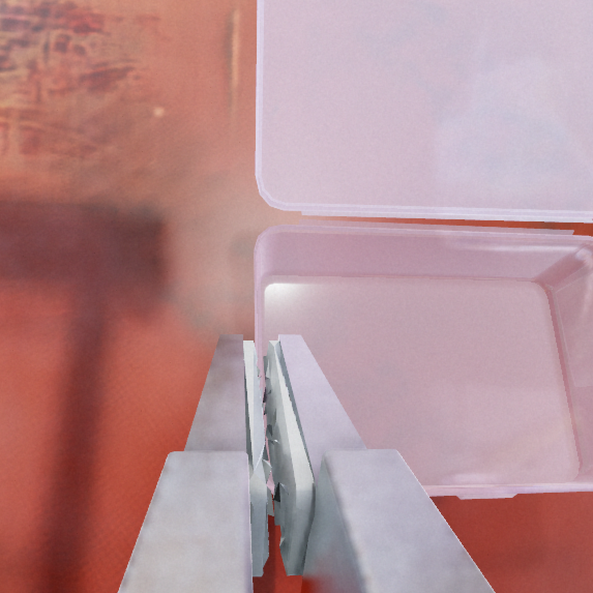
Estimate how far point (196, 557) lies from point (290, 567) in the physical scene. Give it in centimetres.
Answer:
2.2
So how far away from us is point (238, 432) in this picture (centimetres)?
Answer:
3.9
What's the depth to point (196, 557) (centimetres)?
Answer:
1.9
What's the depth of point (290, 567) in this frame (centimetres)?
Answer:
3.4
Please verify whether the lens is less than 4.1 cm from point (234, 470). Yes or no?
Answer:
Yes.
